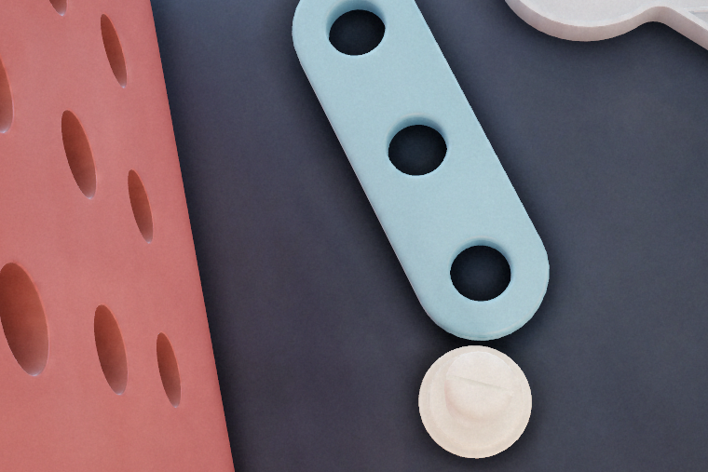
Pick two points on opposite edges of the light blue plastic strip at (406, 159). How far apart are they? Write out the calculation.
Actual span: about 3.3 cm
Opposite edges: (360, 183), (479, 123)
Span in pixels = sqrt((479 - 360)^2 + (183 - 123)^2) = 133 px
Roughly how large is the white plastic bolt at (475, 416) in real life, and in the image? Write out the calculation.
Actual span: about 2.7 cm
Opposite edges: (475, 345), (475, 458)
Span in pixels = 458 - 345 = 113 px
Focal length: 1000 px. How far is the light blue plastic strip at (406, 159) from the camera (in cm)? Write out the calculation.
Distance = focal length * actual span / span in pixels = 1000 * 3.3 / 133 = 24.8 cm
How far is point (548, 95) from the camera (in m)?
0.253
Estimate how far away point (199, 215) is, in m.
0.256
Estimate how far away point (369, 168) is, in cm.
24.6
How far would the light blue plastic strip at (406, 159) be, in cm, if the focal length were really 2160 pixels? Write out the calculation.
Distance = focal length * actual span / span in pixels = 2160 * 3.3 / 133 = 53.6 cm
